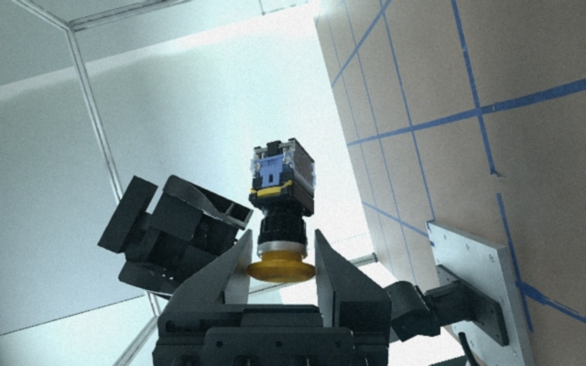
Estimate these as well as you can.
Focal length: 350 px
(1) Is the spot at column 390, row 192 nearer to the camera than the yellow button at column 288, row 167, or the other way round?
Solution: The yellow button at column 288, row 167 is nearer the lens.
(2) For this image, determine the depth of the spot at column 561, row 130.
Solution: 341 mm, roughly.
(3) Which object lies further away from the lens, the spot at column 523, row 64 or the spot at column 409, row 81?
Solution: The spot at column 409, row 81, by depth.
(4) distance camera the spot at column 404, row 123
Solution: 741 mm or so.
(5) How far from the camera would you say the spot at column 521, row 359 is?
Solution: It's 501 mm away.
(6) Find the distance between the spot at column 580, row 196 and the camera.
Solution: Estimated at 341 mm.
